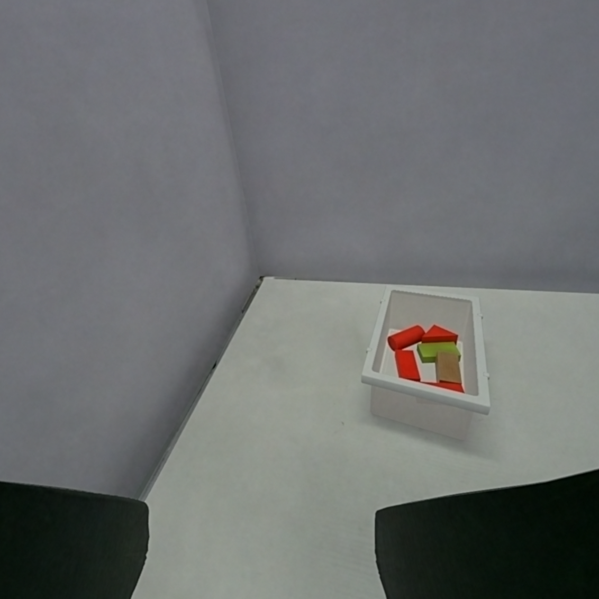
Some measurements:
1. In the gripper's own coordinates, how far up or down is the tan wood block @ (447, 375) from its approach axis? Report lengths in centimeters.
10.3 cm down
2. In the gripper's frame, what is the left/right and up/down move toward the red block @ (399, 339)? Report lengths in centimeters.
18.3 cm right; 7.7 cm down
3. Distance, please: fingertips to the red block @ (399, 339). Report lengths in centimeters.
43.9 cm
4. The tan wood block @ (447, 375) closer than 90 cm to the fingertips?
Yes
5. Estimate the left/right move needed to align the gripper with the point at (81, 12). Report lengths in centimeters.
19.0 cm left
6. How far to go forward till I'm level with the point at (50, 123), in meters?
0.235 m
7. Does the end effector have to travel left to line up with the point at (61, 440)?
Yes
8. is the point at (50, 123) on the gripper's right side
No
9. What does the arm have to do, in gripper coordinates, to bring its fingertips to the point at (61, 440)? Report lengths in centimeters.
20.9 cm left; 13.4 cm down; 24.1 cm forward
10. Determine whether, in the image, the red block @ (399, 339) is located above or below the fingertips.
Above
